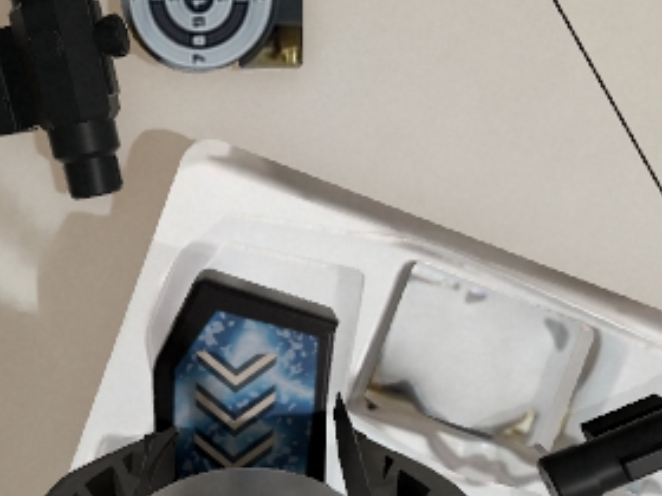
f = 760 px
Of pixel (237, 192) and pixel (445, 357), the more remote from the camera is pixel (445, 357).
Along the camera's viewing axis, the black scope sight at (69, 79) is 22.6 cm out.
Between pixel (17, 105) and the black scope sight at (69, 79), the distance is 2.3 cm.
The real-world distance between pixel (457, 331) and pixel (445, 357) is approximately 1.0 cm.
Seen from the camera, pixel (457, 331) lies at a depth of 25.9 cm.
